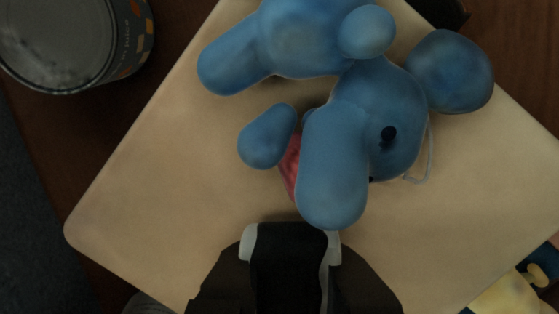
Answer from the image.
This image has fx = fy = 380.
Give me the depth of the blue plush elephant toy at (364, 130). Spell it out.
Ten centimetres

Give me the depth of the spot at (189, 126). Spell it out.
Thirteen centimetres

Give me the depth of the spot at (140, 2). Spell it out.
Twenty centimetres

